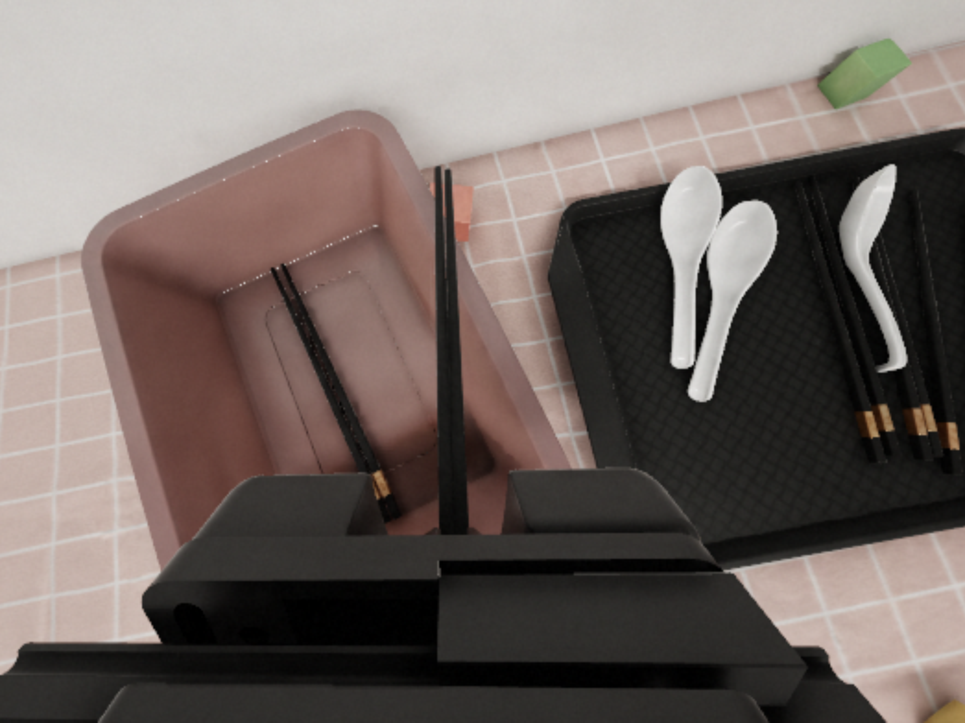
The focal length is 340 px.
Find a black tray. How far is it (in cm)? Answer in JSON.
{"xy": [770, 419], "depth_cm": 26.8}
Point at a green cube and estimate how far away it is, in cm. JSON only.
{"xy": [862, 83], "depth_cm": 29.5}
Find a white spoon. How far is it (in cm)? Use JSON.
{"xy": [751, 235], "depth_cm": 27.7}
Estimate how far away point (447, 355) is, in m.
0.160
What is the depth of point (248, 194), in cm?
24.5
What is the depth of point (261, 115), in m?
0.239
